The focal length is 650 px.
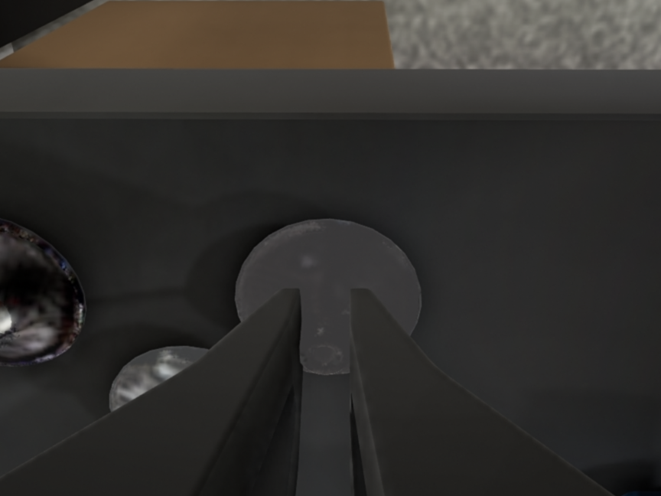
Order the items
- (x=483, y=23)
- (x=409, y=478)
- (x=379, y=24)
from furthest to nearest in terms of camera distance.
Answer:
(x=483, y=23) → (x=379, y=24) → (x=409, y=478)

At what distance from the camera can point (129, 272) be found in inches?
4.46

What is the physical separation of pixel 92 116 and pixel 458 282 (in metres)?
0.065

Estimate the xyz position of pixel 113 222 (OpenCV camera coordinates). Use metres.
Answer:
(-0.036, -0.004, 0.108)

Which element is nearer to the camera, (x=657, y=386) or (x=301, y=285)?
(x=301, y=285)

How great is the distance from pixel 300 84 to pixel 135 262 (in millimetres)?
42

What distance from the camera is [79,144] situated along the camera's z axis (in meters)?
0.101

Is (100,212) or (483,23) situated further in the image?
(483,23)

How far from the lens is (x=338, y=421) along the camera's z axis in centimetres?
13.0

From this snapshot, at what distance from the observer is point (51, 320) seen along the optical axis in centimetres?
10.9

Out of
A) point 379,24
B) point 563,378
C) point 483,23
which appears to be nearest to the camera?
point 563,378

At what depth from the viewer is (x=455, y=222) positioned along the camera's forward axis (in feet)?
0.346

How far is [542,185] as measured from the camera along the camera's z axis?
0.333 ft

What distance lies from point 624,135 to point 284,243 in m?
0.054

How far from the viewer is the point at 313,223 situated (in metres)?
0.098

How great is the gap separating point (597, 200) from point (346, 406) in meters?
0.061

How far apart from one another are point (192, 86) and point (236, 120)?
1.7 centimetres

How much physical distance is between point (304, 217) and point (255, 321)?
0.109 ft

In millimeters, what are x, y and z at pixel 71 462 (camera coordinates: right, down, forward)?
(-17, 14, 44)

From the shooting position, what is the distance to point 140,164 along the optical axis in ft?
0.337

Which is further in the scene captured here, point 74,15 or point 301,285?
point 74,15

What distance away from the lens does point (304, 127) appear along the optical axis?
9.8cm

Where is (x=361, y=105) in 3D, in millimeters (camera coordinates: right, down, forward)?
(5, -22, 101)
